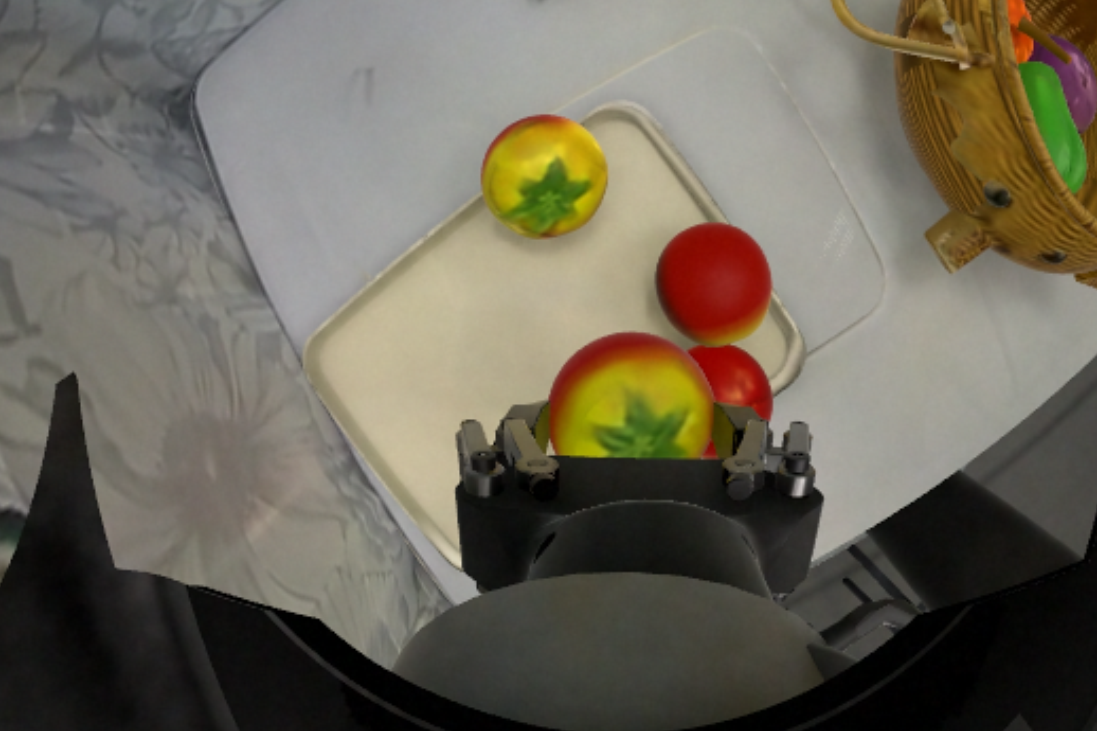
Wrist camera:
<question>For a two-finger grasp, how wide is the red yellow tomato located at (712, 287)?
A) 6.4 cm B) 9.1 cm</question>
<answer>A) 6.4 cm</answer>
<question>I'm curious how wide the yellow tomato located at (562, 179) is.
A) 15.0 cm B) 7.0 cm C) 68.9 cm D) 32.2 cm</question>
<answer>B) 7.0 cm</answer>
<question>How far is the brown wicker basket from where the picture was taken?
A) 10.5 cm B) 21.4 cm</question>
<answer>B) 21.4 cm</answer>
<question>i need the depth for the red yellow tomato located at (712, 287)
A) 51.7 cm B) 26.3 cm</question>
<answer>B) 26.3 cm</answer>
